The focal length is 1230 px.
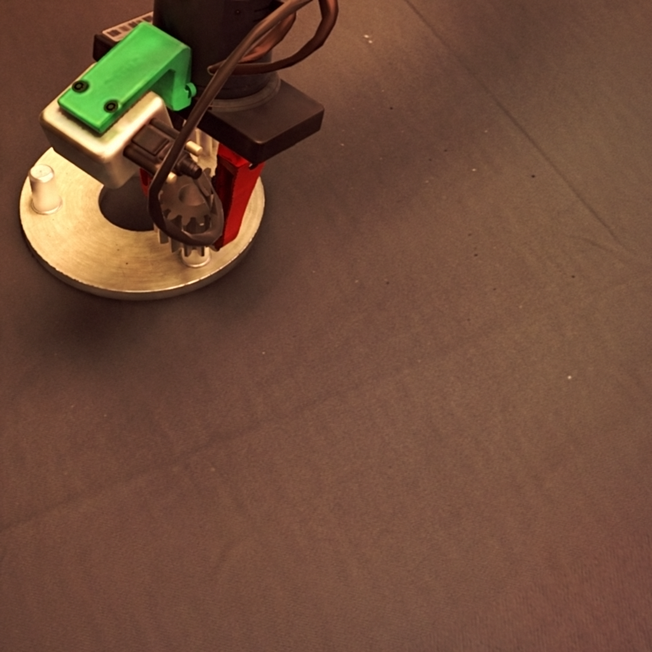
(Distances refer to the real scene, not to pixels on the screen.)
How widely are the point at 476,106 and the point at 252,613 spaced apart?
1.202 ft

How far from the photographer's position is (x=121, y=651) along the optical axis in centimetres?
54.0

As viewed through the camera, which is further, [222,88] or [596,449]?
[596,449]

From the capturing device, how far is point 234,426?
2.019 ft

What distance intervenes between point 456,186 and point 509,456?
0.187 metres

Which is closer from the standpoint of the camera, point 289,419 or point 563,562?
point 563,562

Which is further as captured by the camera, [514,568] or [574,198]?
[574,198]

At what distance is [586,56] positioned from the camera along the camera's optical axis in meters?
0.805

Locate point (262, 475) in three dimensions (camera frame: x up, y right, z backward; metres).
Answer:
(-0.073, -0.031, -0.599)

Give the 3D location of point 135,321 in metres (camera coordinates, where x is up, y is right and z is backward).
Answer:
(0.002, -0.101, -0.653)

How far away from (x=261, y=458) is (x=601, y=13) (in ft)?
1.383

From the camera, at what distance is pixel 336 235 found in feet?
2.290

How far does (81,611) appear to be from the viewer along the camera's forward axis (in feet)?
1.808

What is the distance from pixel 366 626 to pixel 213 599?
0.070 m

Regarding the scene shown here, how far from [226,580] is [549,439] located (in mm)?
178

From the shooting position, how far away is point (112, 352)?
2.099 feet

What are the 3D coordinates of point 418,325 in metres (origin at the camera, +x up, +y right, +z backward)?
(0.000, 0.049, -0.661)

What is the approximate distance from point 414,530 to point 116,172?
21.7 cm

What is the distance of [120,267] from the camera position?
0.665m

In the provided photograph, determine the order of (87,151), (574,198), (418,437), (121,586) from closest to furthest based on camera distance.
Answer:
(87,151) → (121,586) → (418,437) → (574,198)

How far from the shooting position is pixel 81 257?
0.668m

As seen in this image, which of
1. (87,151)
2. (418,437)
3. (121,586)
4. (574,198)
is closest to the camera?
(87,151)

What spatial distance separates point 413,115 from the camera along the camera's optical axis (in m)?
0.762
